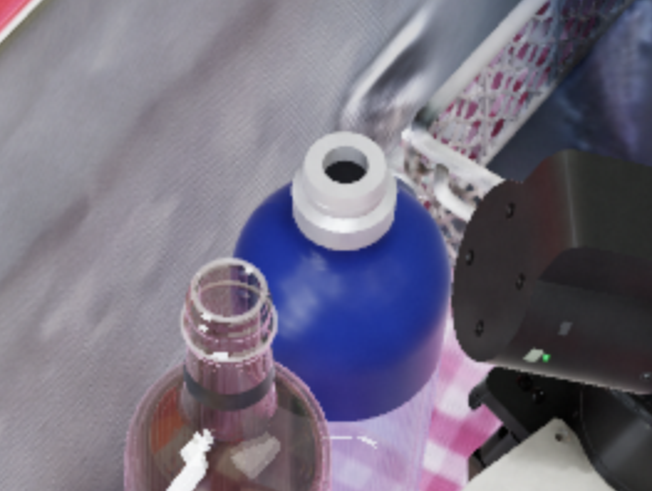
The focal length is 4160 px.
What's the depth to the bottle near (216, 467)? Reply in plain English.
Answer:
The bottle near (216, 467) sits about 1.45 metres away.
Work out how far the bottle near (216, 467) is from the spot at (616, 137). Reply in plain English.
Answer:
Best guess: 0.34 metres.
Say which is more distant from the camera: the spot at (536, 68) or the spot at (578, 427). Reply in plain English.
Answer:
The spot at (536, 68), it's more distant.
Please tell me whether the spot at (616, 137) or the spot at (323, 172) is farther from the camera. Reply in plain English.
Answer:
The spot at (616, 137) sits farther back.
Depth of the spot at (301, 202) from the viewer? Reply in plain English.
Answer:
Approximately 1.49 metres.
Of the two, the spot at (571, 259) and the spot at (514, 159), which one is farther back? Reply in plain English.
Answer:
The spot at (514, 159).
